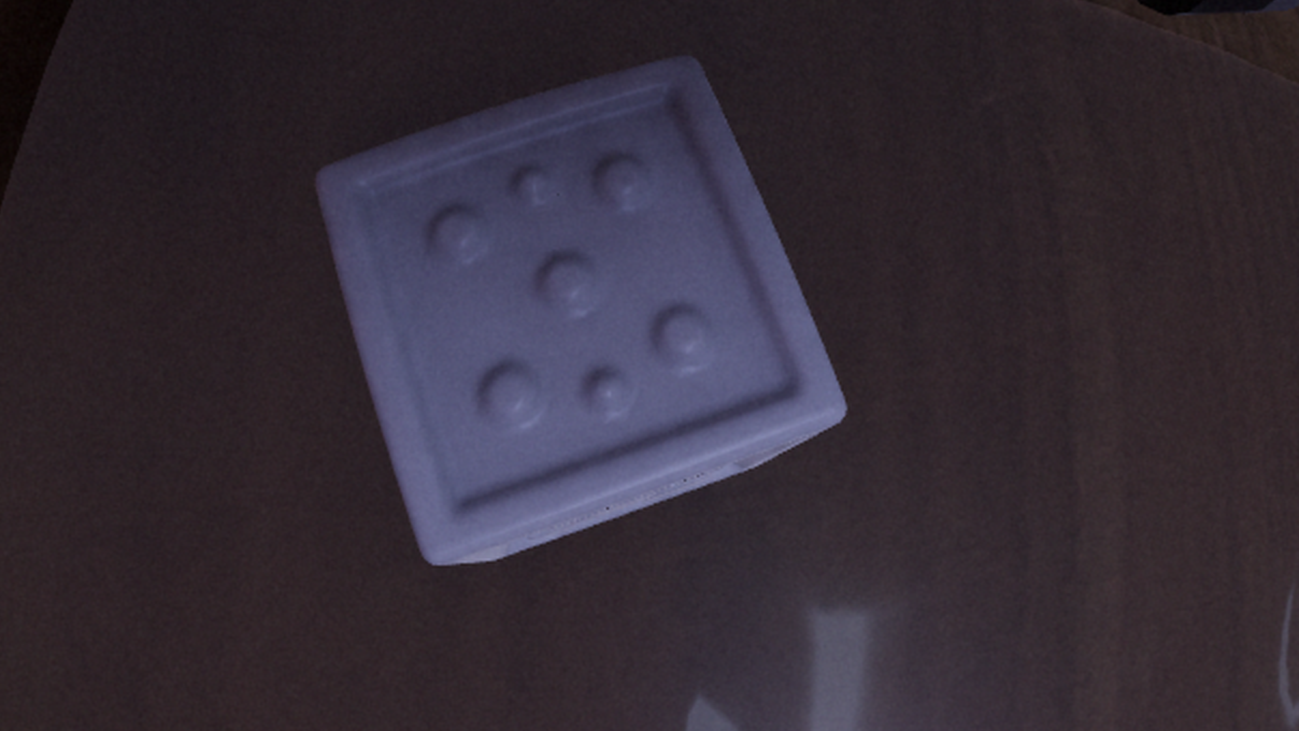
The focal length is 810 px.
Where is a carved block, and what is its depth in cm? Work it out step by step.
Position in the image: (566, 370)
Edge pixels: (365, 377), (775, 234)
Apparent size = √((775 - 365)² + (377 - 234)²) = 434 px
Real size ≈ 5.1 cm
Distance = focal length × real size / apparent size = 810 × 5.1 / 434 = 9.5 cm
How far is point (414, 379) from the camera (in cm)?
9.1
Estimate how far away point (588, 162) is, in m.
0.096
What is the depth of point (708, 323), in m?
0.094
